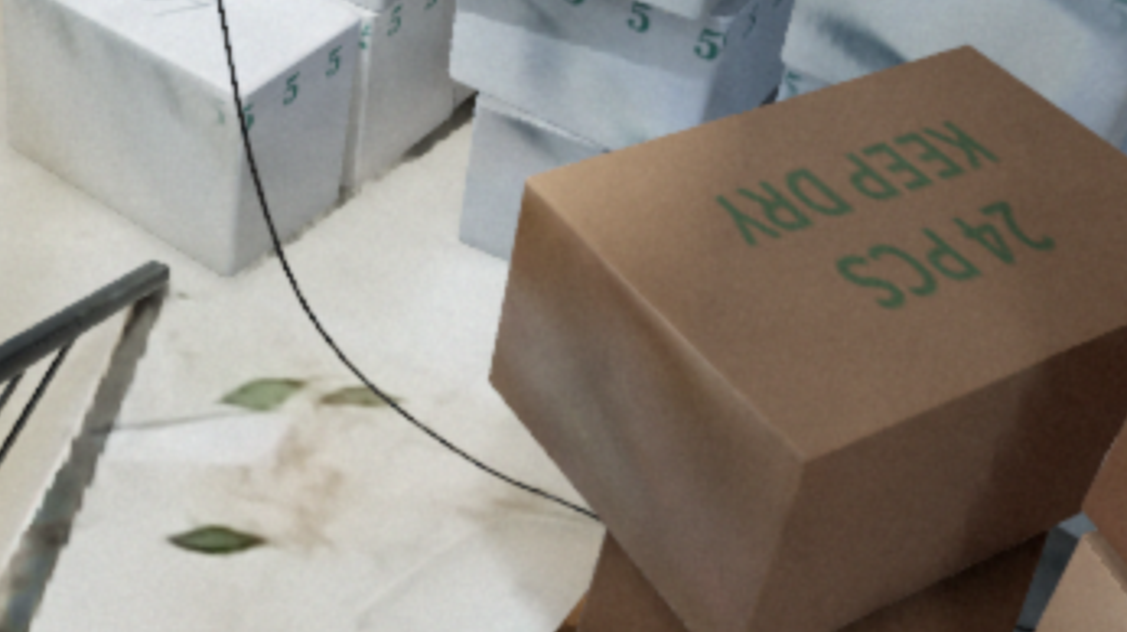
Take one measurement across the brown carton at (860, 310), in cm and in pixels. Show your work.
Actual size ≈ 21.4 cm
Endpoints: (763, 104), (979, 560)
Size in pixels = √((979 − 763)² + (560 − 104)²) = 505 px
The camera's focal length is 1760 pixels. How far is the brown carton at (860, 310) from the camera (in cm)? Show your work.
Depth = focal length × actual size ÷ size in pixels = 1760 × 21.4 ÷ 505 = 74.6 cm
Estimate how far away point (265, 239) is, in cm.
136.6
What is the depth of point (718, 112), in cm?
123.7
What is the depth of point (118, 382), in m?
1.256
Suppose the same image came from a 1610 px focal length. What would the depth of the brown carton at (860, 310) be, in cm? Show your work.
Depth = focal length × actual size ÷ size in pixels = 1610 × 21.4 ÷ 505 = 68.2 cm
